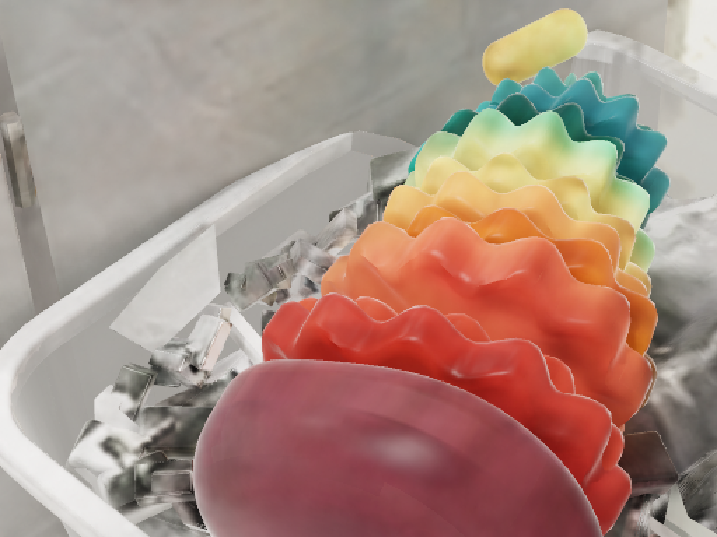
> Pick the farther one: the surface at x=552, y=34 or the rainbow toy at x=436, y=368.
The surface at x=552, y=34
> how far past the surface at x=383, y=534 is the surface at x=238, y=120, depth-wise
9.8 in
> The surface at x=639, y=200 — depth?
25.1 in
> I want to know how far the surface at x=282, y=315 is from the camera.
22.7 in
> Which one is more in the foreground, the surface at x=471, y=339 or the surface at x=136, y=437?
The surface at x=471, y=339
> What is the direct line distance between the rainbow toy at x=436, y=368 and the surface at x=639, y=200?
6.1 in
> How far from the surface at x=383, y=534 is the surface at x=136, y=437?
7.7 in
